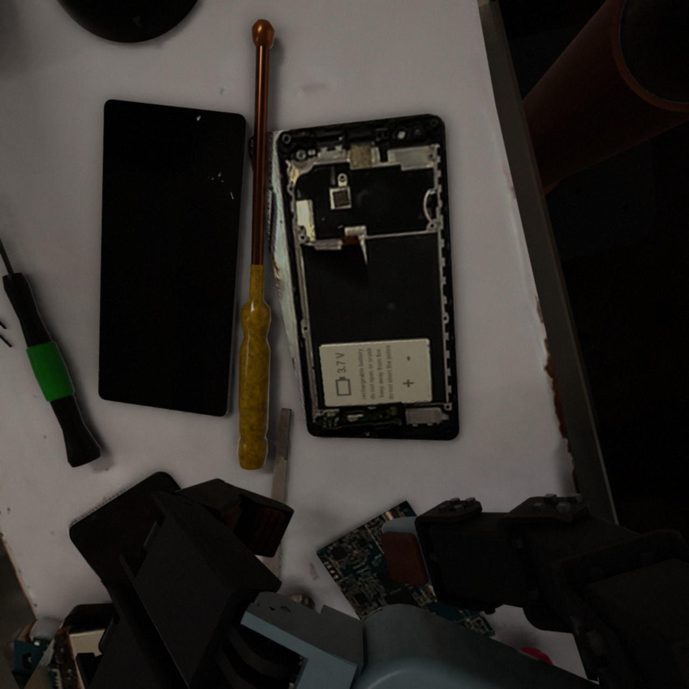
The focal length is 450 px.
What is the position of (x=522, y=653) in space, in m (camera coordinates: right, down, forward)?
(0.041, 0.070, 0.102)

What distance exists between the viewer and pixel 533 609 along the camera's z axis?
0.445 feet

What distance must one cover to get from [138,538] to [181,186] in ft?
0.64

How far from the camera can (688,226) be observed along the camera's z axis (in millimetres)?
1223

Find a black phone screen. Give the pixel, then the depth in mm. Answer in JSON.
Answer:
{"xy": [192, 180], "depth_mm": 216}

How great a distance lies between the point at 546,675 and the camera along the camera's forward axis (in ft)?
0.31

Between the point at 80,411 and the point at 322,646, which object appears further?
the point at 80,411

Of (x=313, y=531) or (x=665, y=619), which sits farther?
(x=313, y=531)

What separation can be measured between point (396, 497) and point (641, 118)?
47.3 centimetres

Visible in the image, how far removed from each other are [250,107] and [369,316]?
0.11 meters

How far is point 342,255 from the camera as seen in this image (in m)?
0.21

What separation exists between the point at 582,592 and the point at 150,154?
0.781 ft

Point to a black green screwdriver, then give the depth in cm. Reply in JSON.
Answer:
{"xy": [38, 335], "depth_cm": 23.2}

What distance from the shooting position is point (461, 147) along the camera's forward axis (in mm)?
206

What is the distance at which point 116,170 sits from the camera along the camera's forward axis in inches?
8.61

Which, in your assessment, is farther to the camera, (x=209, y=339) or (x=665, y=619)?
(x=209, y=339)

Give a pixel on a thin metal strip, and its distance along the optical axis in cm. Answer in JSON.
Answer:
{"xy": [283, 463], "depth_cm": 24.1}

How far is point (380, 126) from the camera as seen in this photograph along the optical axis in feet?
0.67

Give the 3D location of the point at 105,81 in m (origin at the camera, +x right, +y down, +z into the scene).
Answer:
(-0.115, -0.126, 0.216)

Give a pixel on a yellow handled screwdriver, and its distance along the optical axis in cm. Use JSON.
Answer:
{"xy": [260, 354], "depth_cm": 21.8}

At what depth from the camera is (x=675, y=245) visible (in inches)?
48.61
